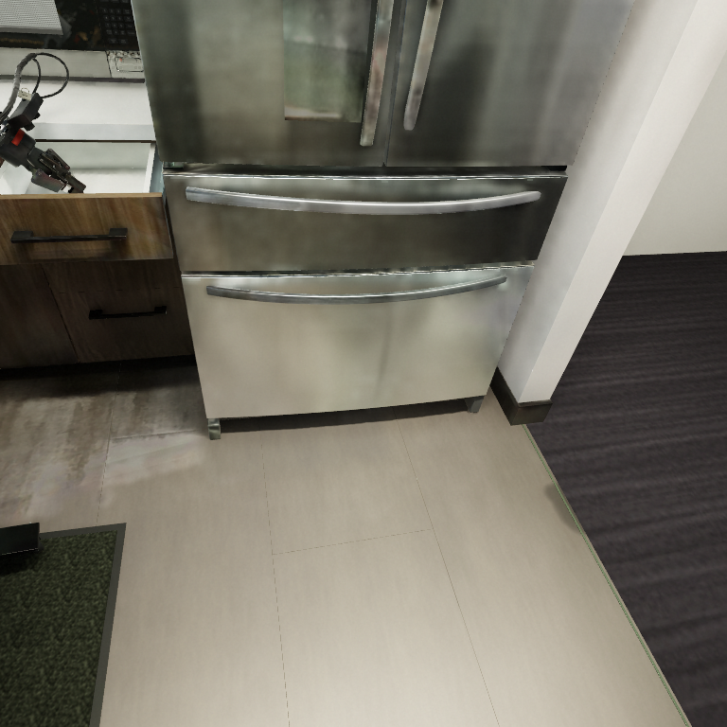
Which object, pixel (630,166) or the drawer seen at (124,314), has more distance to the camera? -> drawer seen at (124,314)
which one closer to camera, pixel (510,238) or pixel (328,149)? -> pixel (328,149)
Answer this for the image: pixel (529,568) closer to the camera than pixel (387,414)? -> yes
